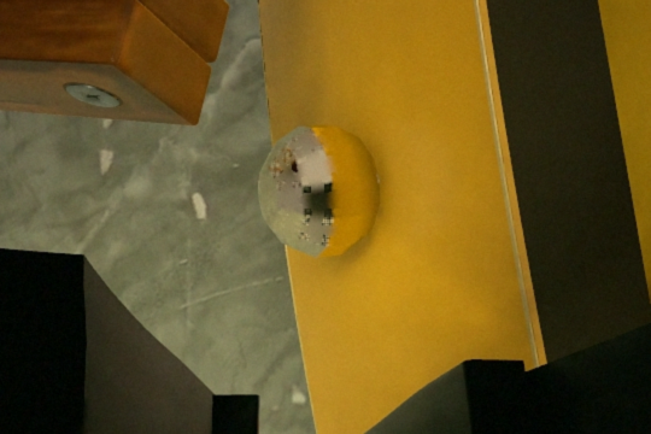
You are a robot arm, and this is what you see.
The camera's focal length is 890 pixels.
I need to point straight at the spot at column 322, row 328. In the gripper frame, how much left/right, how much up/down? right 7 mm, down 45 mm
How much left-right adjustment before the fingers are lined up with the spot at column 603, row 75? right 39 mm
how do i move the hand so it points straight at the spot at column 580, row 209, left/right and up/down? right 35 mm, up 0 mm
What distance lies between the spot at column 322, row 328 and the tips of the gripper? 94 mm
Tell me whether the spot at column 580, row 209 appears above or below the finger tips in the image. above
